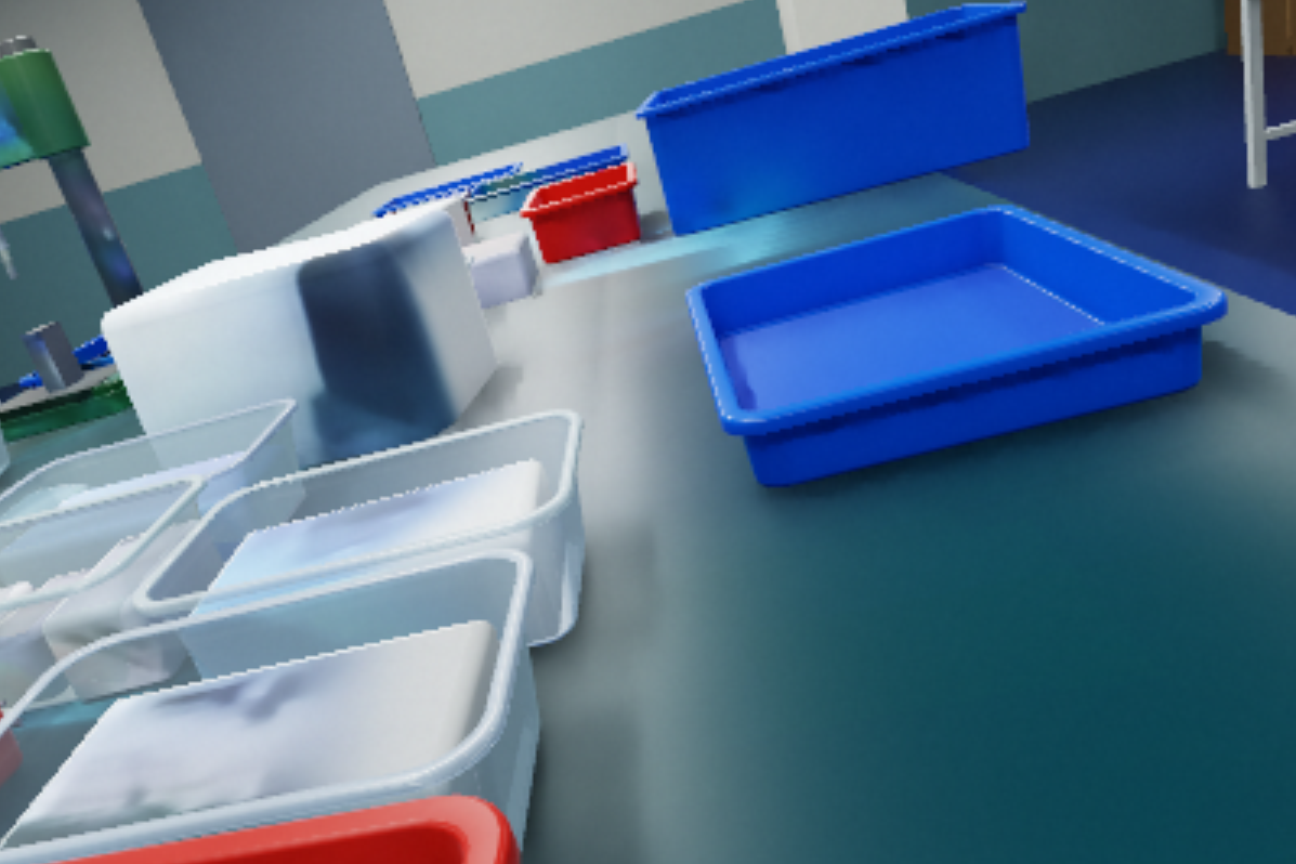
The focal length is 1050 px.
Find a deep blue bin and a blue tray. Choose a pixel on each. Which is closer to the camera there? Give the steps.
Deep blue bin: pixel (735, 131), depth: about 110.5 cm
Blue tray: pixel (979, 306), depth: about 65.7 cm
Depths: 65.7 < 110.5
Closer: blue tray
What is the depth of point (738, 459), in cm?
54.5
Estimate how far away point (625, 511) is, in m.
0.52
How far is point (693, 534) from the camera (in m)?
0.48
